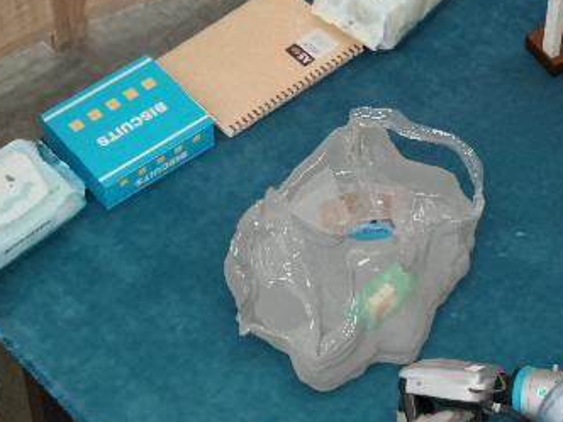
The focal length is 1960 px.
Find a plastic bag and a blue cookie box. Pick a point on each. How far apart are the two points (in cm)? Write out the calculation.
Plastic bag: at (297, 255), depth: about 208.3 cm
Blue cookie box: at (138, 127), depth: about 235.4 cm
Offset in the image plane: about 23.7 cm
Depth offset = 235.4 - 208.3 = 27.1 cm
Distance = sqrt(offset in the image plane^2 + depth offset^2) = sqrt(23.7^2 + 27.1^2) = 36.0 cm
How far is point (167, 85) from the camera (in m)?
2.400
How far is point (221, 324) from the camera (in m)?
2.228
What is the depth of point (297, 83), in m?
2.455
